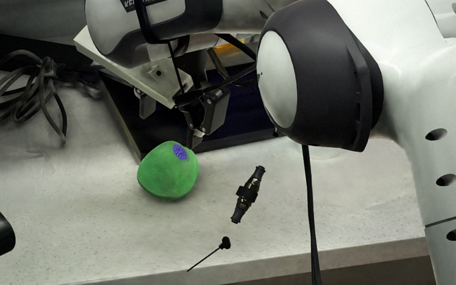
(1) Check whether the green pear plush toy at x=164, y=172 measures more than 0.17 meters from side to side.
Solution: No
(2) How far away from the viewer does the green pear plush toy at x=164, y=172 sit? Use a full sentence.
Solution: The estimated depth of the green pear plush toy at x=164, y=172 from the camera is 1.61 meters.
